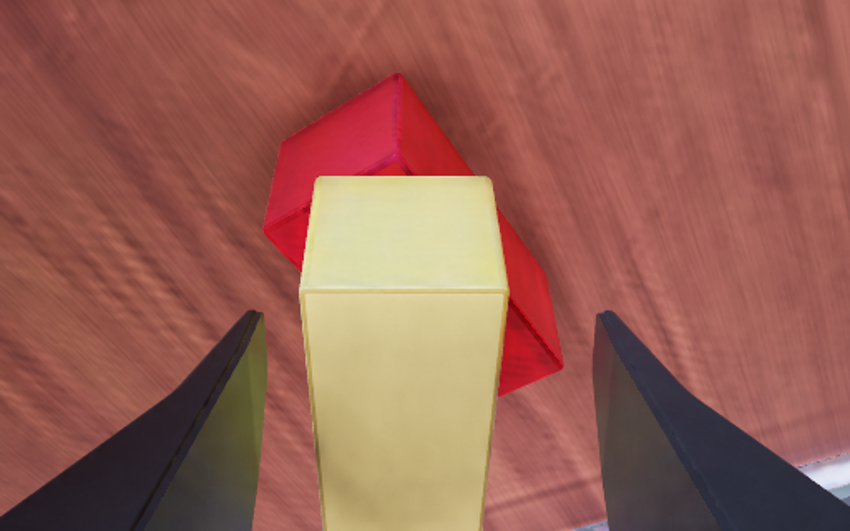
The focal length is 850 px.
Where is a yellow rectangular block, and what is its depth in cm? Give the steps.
Pixel: (442, 306)
Opposite edges: (305, 353), (503, 353)
Size in pixels = 503 - 305 = 198 px
Actual size ~ 2.9 cm
Depth = focal length * actual size / size in pixels = 850 * 2.9 / 198 = 12.4 cm
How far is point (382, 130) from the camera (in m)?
0.145
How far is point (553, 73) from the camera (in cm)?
16.1
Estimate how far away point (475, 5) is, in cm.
15.2
